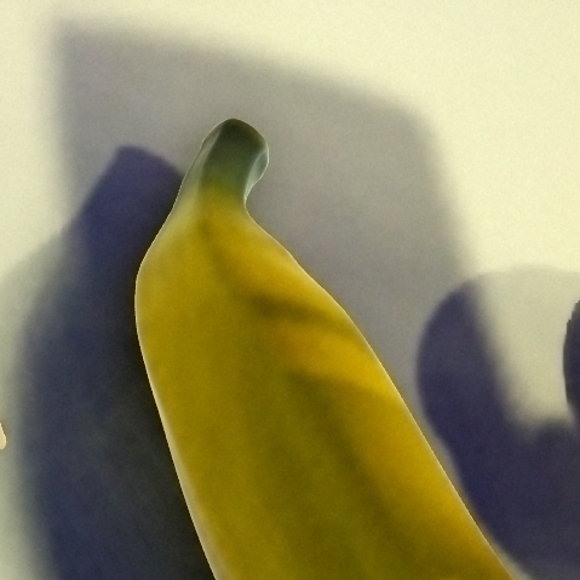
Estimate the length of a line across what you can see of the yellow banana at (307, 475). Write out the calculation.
Actual span ~ 3.2 cm
Edges: (199, 542), (410, 412)
Span in the image = sqrt((410 - 199)**2 + (542 - 412)**2) = 248 px
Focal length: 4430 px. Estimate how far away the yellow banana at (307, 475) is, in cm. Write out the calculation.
Distance from the camera = focal length * actual span / span in the image = 4430 * 3.2 / 248 = 57.2 cm
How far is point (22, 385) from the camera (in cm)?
58.6
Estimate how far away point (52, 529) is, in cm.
57.7
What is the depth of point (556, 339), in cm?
65.9
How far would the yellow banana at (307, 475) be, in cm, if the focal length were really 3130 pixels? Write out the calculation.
Distance from the camera = focal length * actual span / span in the image = 3130 * 3.2 / 248 = 40.4 cm
